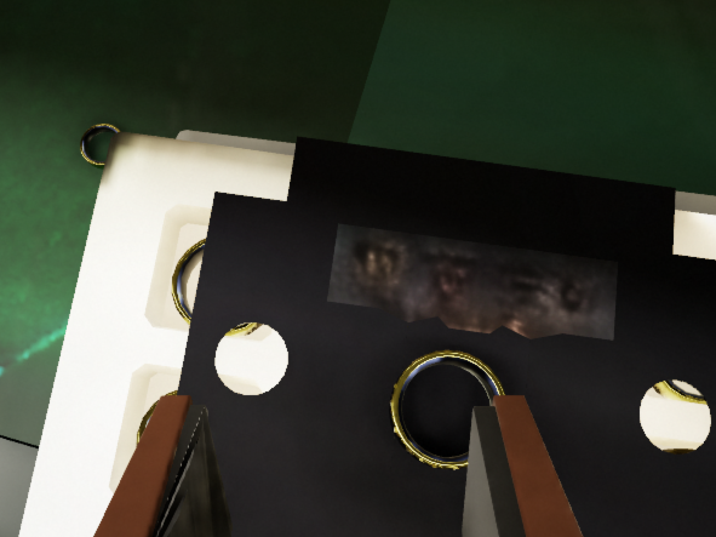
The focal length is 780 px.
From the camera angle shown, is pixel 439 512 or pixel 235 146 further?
pixel 235 146

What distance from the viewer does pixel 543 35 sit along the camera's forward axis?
43.0cm

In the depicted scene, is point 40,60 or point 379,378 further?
point 40,60

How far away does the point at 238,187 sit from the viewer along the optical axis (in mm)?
173

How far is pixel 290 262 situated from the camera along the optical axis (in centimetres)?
16.8

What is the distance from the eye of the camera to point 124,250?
169mm

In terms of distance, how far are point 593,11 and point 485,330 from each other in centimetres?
32.7

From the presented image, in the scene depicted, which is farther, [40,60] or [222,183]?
[40,60]

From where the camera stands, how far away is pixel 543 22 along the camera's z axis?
432 millimetres

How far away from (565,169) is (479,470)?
335 mm

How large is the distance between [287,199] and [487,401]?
6.1 cm

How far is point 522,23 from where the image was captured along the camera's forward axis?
1.416ft

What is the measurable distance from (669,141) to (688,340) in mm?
281

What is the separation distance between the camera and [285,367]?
164 mm

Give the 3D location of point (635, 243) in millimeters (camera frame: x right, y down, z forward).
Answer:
(61, -6, 171)

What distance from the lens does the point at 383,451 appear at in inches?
6.29

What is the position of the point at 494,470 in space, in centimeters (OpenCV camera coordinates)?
(1.7, 2.5, 9.7)
